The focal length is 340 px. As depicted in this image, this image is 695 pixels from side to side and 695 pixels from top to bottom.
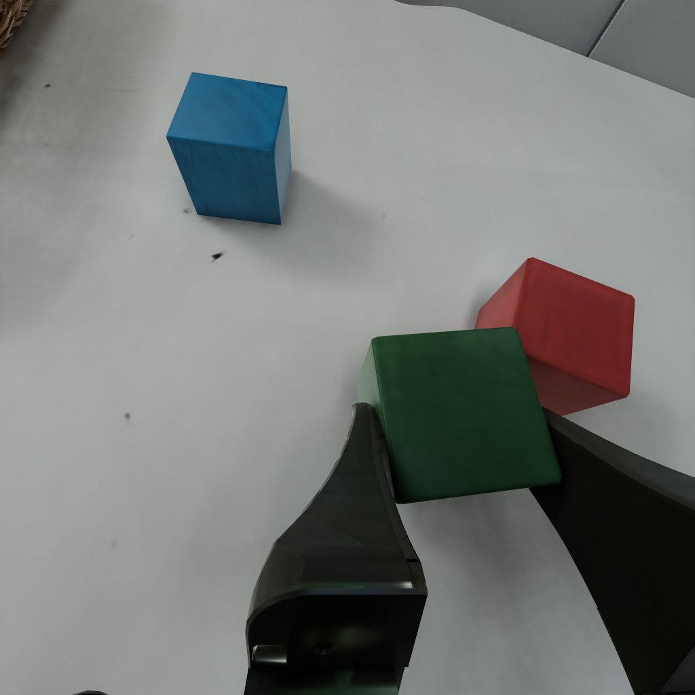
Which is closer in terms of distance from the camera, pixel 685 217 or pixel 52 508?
pixel 52 508

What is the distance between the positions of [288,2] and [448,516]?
41.6 centimetres

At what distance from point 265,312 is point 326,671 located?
6.02 inches

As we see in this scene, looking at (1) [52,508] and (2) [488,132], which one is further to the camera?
(2) [488,132]

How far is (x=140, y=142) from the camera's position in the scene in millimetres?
220

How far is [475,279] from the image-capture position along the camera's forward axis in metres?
0.205

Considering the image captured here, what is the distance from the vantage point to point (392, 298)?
0.637 ft

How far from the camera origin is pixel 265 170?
170 millimetres

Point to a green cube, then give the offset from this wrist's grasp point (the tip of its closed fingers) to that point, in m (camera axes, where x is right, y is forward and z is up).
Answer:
(455,384), offset (-0.001, -0.018, 0.016)

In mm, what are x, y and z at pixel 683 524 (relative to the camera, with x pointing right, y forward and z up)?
(65, 66, -34)

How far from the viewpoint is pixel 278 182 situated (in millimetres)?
182

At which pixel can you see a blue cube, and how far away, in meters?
(209, 130), 0.161 meters

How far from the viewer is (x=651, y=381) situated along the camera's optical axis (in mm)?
191

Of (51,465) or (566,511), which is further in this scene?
(51,465)

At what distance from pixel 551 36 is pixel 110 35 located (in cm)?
39.3

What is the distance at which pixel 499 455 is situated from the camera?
0.098 meters

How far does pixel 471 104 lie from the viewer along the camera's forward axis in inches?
10.64

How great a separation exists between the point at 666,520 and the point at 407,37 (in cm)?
38.0

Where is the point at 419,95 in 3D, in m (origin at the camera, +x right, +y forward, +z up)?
(0.057, 0.268, 0.197)
